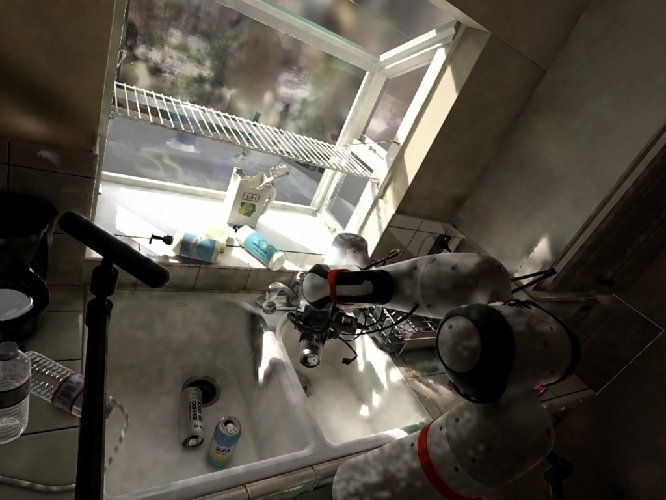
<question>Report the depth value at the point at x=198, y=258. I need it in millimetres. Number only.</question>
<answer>1092</answer>
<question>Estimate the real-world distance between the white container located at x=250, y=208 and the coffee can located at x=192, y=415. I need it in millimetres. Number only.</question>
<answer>670</answer>
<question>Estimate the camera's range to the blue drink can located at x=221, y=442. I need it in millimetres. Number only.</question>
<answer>945</answer>
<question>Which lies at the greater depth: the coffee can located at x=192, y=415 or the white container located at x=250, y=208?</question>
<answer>white container</answer>
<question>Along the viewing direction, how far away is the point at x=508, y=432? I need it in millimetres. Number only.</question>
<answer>465</answer>
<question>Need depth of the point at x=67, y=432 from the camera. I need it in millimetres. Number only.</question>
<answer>688</answer>
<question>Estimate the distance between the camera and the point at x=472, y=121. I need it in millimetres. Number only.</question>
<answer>1231</answer>
